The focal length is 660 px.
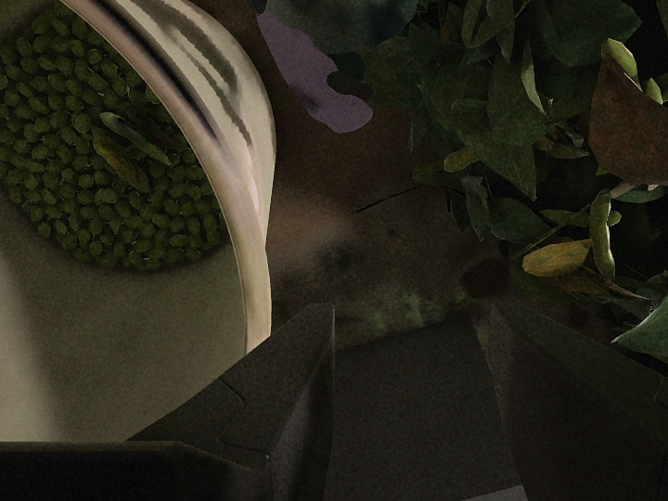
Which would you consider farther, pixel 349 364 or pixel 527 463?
pixel 349 364

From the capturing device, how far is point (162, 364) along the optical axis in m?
0.366

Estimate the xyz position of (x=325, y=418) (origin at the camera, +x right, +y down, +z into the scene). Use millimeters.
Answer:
(-1, 23, 92)

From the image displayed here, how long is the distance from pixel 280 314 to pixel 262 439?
44.9 cm

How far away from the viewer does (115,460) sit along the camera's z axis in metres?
0.036

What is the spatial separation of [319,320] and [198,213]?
0.385 m

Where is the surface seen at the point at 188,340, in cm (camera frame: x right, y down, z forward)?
(-8.2, 5.1, 37.4)

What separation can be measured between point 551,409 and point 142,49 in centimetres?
14.7

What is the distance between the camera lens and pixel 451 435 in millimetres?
382

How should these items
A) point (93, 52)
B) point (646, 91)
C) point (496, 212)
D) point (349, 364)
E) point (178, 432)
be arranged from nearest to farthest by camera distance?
point (178, 432), point (646, 91), point (496, 212), point (93, 52), point (349, 364)

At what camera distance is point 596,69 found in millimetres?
273

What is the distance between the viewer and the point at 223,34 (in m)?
0.391

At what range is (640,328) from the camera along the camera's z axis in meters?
0.335

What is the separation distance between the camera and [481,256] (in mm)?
487

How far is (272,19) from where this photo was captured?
213 millimetres

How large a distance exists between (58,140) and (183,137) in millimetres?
85

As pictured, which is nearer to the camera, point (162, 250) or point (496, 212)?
point (496, 212)

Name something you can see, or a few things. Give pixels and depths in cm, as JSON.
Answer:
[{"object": "green pod", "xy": [132, 112], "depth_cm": 42.5}]
